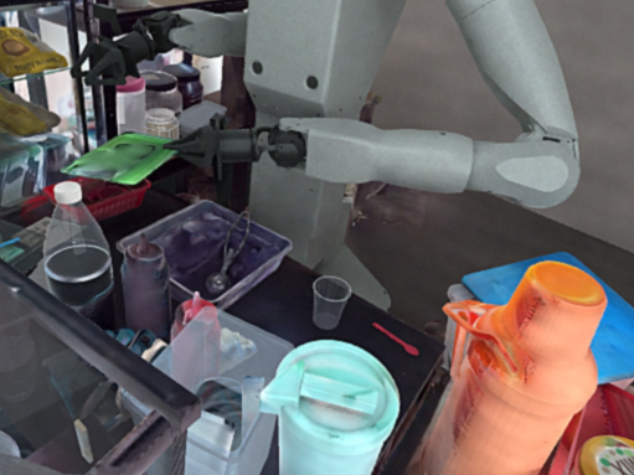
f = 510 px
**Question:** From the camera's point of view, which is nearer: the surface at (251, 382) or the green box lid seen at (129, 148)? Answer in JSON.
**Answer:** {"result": "surface at (251, 382)"}

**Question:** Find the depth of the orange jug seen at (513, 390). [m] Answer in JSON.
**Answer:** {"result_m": 0.566}

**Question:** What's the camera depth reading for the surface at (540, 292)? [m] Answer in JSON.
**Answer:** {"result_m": 0.544}

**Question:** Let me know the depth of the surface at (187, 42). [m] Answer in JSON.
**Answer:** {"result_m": 1.041}

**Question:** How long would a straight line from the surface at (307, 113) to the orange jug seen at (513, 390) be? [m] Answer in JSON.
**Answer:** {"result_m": 0.631}

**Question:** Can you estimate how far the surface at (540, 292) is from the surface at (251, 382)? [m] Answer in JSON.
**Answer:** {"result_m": 0.311}

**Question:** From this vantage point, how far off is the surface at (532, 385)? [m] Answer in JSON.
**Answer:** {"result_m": 0.557}

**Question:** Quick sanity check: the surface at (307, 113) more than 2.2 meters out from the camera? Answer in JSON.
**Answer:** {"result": false}

